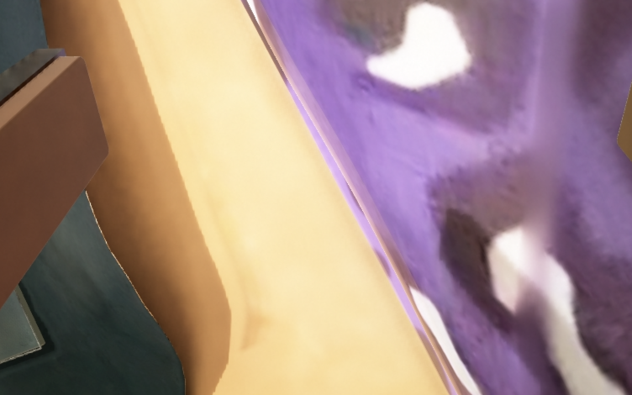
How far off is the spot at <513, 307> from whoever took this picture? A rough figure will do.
16cm
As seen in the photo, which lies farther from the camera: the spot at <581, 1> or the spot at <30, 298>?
the spot at <30, 298>
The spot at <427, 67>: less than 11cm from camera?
no
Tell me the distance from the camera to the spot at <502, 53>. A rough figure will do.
15cm
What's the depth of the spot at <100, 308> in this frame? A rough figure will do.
29cm
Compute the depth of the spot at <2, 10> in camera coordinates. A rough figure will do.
27cm
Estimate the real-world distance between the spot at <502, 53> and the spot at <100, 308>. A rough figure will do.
23cm
